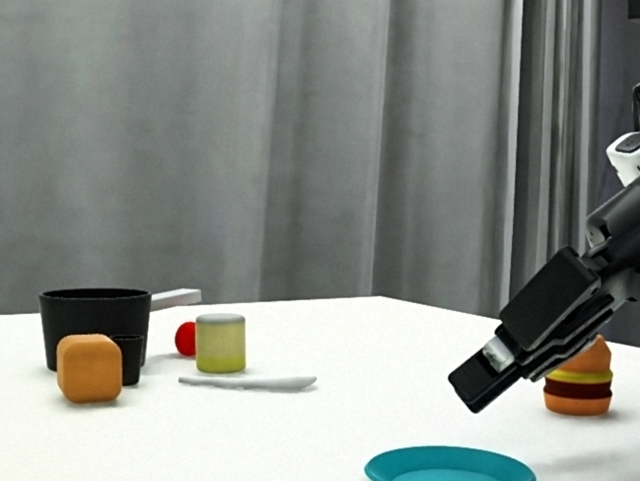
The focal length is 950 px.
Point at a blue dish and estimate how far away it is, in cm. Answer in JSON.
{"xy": [441, 470], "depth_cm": 56.9}
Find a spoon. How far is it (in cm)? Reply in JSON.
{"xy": [302, 380], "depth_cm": 79.6}
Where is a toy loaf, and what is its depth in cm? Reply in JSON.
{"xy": [102, 361], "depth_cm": 72.7}
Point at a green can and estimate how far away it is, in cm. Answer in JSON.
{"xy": [226, 355], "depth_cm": 85.8}
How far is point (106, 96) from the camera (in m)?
1.95
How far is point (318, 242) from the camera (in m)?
2.26
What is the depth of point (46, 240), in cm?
189.8
